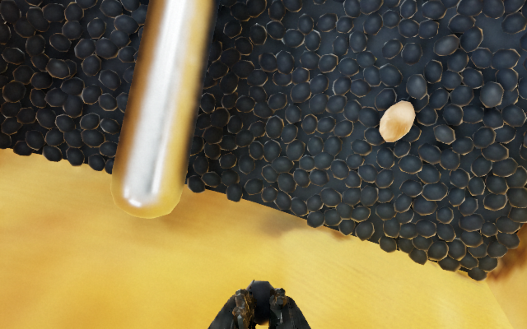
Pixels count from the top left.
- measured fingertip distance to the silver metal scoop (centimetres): 7.1
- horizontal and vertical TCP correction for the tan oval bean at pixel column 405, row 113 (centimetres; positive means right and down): [+5.1, -1.6]
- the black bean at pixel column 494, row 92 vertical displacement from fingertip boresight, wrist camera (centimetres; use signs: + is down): -2.5
